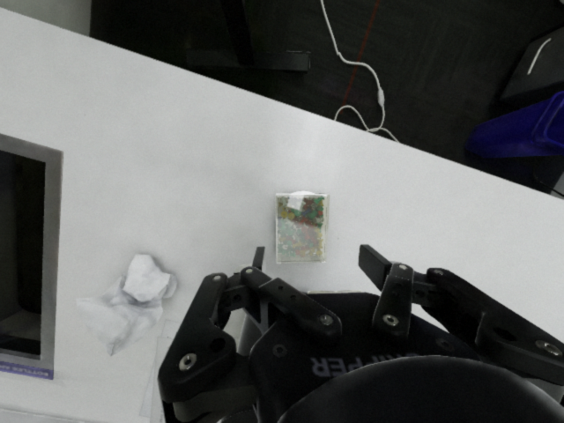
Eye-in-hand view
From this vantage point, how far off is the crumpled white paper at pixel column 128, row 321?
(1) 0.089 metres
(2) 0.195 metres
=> (2)
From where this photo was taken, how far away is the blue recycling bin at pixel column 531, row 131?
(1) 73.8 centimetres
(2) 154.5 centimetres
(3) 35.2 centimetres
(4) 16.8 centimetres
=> (1)
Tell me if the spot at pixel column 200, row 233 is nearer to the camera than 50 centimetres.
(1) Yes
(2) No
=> (1)
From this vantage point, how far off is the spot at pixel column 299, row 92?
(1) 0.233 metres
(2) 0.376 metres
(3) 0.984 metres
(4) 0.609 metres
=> (3)
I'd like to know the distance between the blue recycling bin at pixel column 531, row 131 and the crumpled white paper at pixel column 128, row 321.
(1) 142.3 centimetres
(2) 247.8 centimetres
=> (1)
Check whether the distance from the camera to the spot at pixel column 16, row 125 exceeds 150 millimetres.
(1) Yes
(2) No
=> (1)
